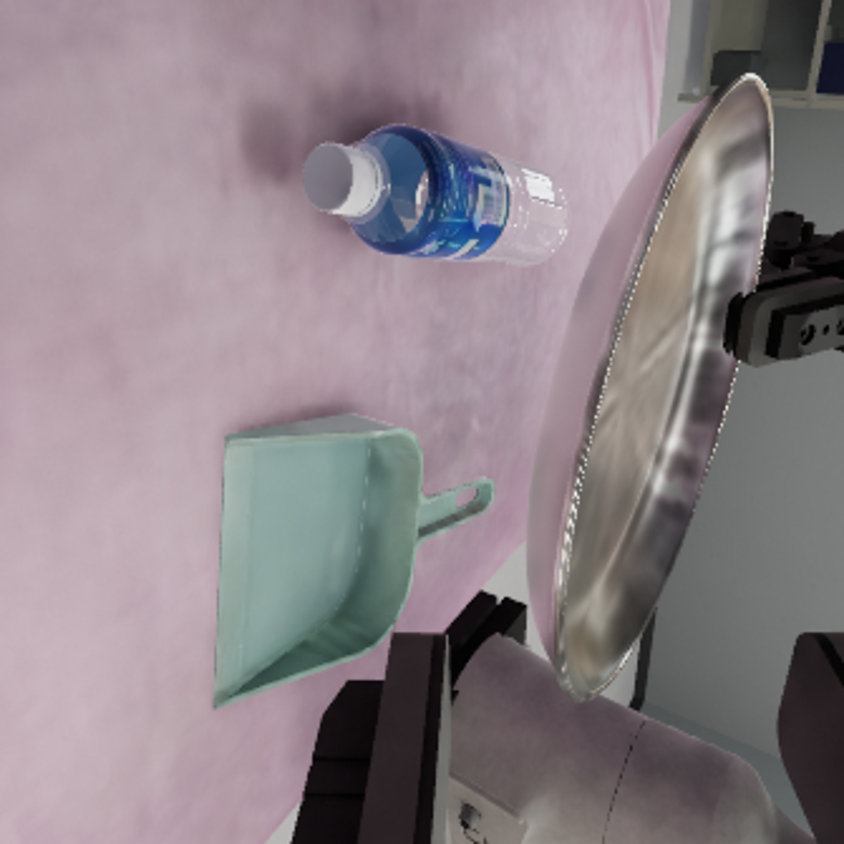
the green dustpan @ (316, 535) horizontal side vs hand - Left.
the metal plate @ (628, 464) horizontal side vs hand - Right.
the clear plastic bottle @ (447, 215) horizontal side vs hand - Left.
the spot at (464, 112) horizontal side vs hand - Left.
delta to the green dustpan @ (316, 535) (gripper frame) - 0.11 meters left, 0.18 meters down, 0.27 meters forward.
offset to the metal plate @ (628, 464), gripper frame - 0.02 meters right, 0.03 meters down, 0.10 meters forward.
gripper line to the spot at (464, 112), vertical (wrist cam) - 0.03 meters up.
